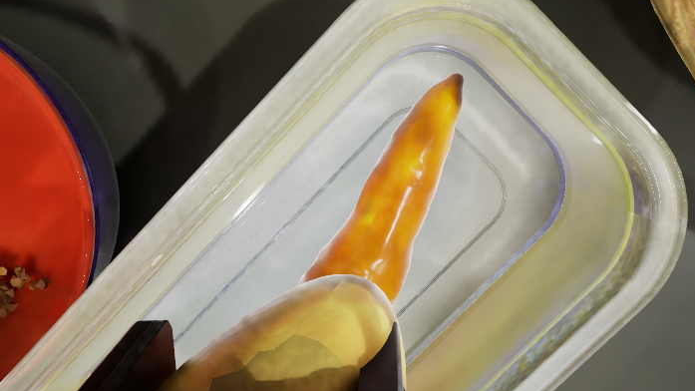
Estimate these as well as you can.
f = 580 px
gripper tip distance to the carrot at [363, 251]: 87 millimetres
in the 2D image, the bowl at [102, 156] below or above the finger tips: above
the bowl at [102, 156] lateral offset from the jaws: left by 75 millimetres
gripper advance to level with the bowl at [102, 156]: 93 millimetres
